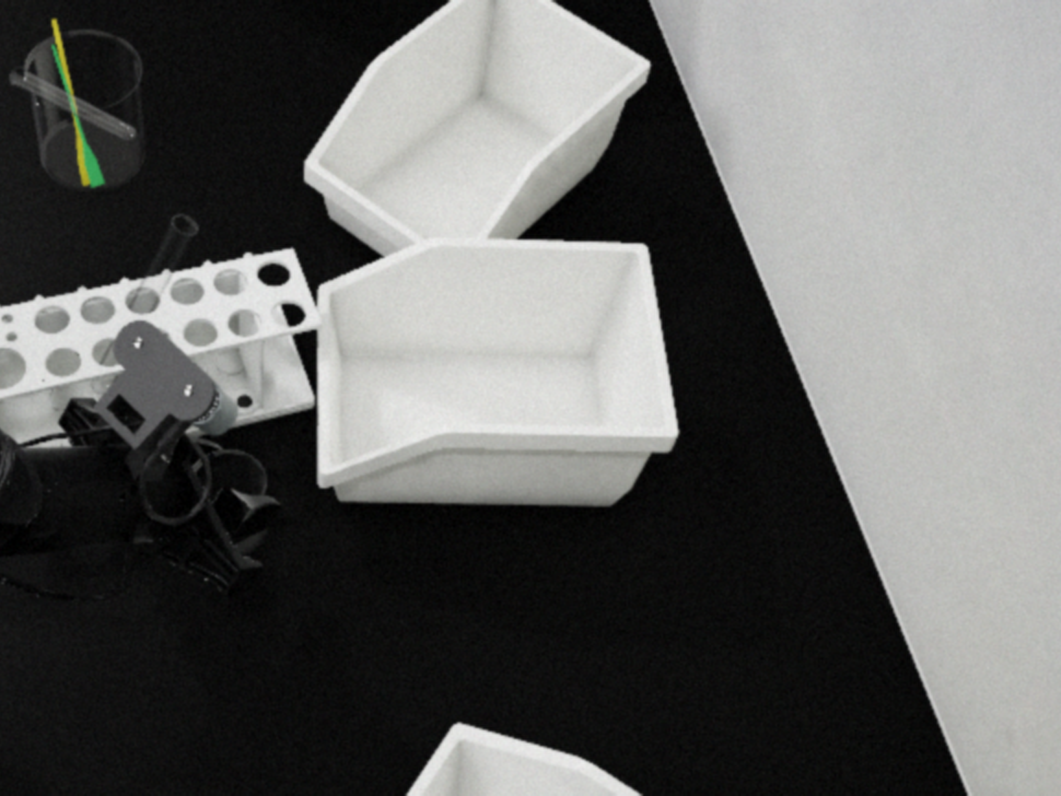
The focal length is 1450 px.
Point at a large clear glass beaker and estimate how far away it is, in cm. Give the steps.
Pixel: (115, 81)
Edges: (83, 29), (91, 191)
Apparent span = √((91 − 83)² + (191 − 29)²) = 162 px
Physical span ≈ 12.1 cm
Distance from the camera = focal length × physical span / apparent span = 1450 × 12.1 / 162 = 108.3 cm
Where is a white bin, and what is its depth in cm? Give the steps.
Pixel: (459, 91)
Edges: (372, 62), (567, 192)
Apparent span = √((567 − 372)² + (192 − 62)²) = 234 px
Physical span ≈ 18.6 cm
Distance from the camera = focal length × physical span / apparent span = 1450 × 18.6 / 234 = 115.3 cm
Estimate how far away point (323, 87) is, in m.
1.21
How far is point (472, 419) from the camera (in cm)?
103.4
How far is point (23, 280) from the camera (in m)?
1.08
